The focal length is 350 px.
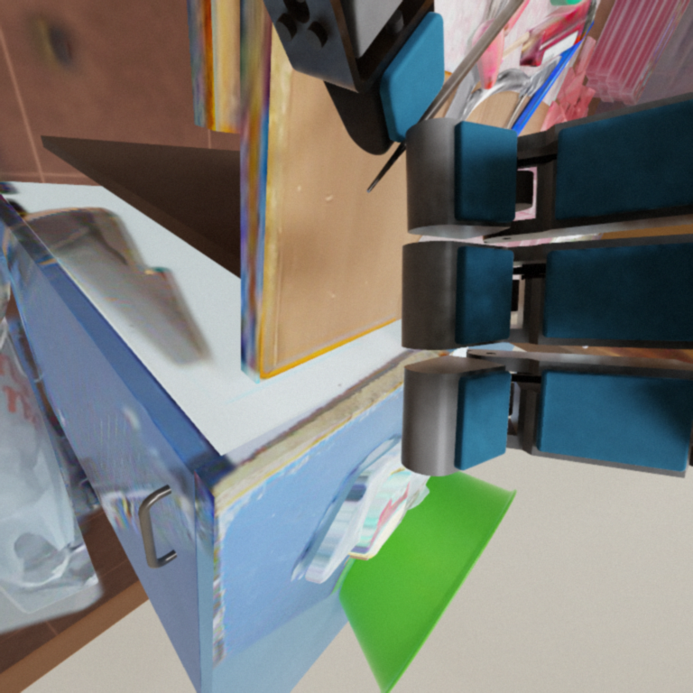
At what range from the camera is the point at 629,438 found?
0.278 feet

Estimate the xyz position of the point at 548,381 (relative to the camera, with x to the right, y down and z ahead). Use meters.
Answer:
(0.052, 0.009, 0.090)

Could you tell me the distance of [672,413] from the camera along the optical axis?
8.1 centimetres

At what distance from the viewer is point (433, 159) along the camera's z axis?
8.3 cm

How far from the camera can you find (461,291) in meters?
0.078

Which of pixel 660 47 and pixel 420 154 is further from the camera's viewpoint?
pixel 660 47

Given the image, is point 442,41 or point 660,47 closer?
point 442,41

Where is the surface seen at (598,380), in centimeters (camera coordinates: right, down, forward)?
(6.2, 0.8, 8.6)

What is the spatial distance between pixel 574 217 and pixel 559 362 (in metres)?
0.037

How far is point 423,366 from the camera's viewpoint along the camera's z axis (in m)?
0.086

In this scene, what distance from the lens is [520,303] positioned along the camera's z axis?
0.342 feet

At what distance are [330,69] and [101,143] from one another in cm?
78.6

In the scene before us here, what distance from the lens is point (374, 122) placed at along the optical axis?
0.288ft

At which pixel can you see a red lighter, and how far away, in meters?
(542,42), 0.226 meters

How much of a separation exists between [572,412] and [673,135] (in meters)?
0.067

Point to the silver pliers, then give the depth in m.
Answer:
(530,86), 0.255 m

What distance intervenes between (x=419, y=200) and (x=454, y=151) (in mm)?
14

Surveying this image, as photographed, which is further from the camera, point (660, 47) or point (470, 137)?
point (660, 47)

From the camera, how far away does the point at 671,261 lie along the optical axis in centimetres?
7.8

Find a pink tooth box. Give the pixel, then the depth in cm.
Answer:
[607,61], 31.7 cm
